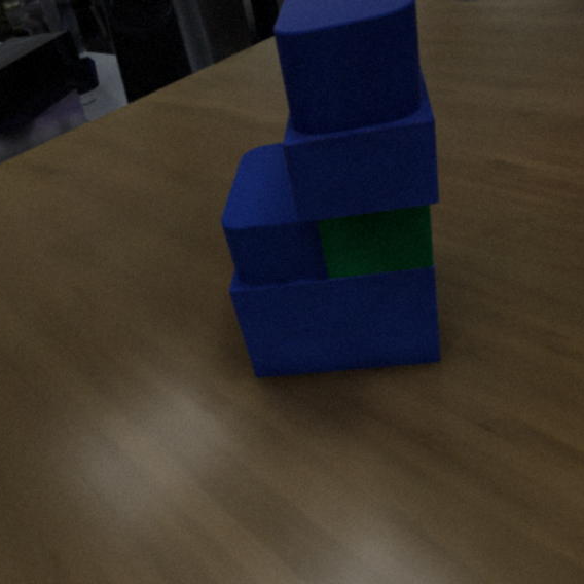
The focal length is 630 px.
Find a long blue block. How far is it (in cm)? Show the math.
Pixel: (332, 96)
Edges: (290, 111), (429, 100)
Apparent span = √((429 - 290)² + (111 - 100)²) = 139 px
Physical span ≈ 2.9 cm
Depth = focal length × physical span / apparent span = 630 × 2.9 / 139 = 13.1 cm
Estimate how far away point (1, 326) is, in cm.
28.5
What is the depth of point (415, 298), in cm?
19.0
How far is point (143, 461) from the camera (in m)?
0.200
